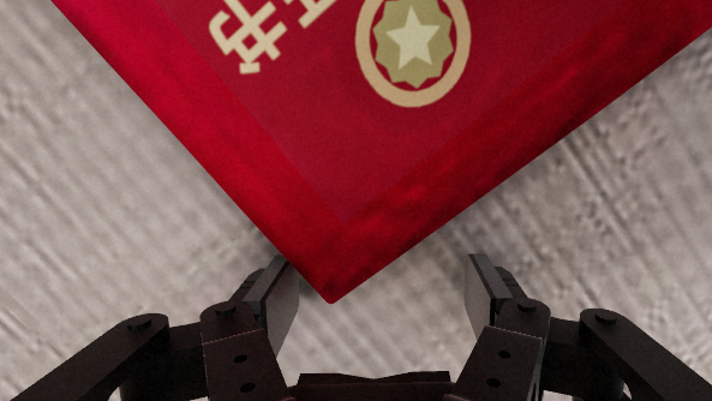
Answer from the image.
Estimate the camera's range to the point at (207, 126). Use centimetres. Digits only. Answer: 13.5
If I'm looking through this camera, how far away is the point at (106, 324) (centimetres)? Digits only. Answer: 17.8
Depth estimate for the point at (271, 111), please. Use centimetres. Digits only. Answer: 13.1
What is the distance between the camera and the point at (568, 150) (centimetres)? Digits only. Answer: 13.6
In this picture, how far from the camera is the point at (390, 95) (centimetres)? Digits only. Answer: 12.6
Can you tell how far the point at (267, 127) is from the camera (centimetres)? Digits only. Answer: 13.3
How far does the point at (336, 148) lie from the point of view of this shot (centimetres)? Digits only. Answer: 13.2
